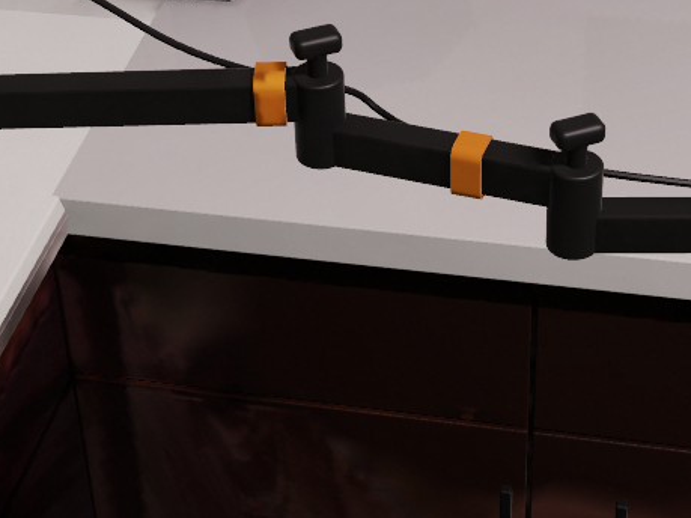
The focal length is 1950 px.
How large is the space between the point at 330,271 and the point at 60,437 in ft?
1.016

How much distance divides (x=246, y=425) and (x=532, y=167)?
818 mm

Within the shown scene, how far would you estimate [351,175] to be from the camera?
5.340 feet

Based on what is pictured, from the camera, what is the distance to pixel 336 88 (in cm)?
100.8

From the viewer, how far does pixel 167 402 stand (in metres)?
1.766

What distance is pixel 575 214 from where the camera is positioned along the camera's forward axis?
39.04 inches

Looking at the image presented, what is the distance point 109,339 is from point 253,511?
0.226m

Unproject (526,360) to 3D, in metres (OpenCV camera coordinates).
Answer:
(0.152, 0.086, 1.645)

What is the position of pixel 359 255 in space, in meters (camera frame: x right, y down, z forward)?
(0.011, -0.003, 1.585)

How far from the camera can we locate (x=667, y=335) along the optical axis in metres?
1.596

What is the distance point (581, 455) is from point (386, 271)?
0.246 meters

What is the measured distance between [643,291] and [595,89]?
24.7 cm

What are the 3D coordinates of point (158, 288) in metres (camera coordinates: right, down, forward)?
(-0.162, 0.025, 1.686)

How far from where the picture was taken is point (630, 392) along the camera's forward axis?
1641mm

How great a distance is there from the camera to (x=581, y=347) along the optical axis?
1623mm

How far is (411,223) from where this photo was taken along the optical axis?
5.152ft

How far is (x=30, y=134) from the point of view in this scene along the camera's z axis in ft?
5.559
